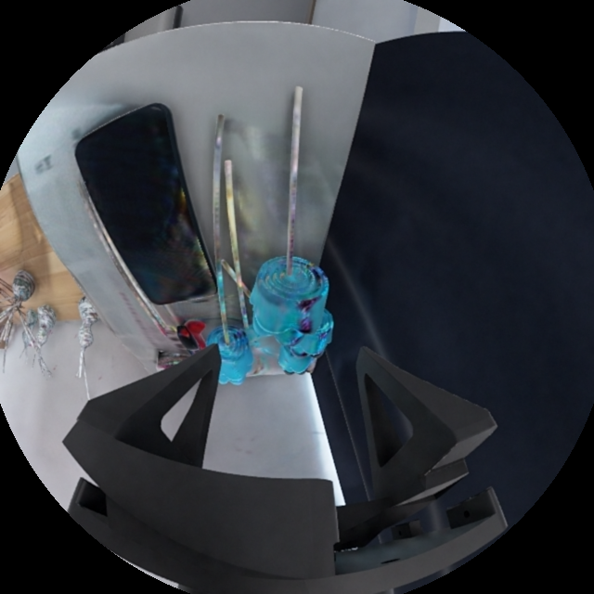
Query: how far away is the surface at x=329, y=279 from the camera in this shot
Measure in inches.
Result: approx. 12.7 in
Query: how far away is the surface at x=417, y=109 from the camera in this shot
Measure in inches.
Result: approx. 4.1 in
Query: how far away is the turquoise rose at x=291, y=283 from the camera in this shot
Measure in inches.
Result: approx. 5.9 in
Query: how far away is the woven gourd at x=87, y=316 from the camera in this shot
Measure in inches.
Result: approx. 12.0 in
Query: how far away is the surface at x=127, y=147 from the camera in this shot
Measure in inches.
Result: approx. 3.0 in
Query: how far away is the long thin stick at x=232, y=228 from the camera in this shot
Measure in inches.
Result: approx. 5.6 in
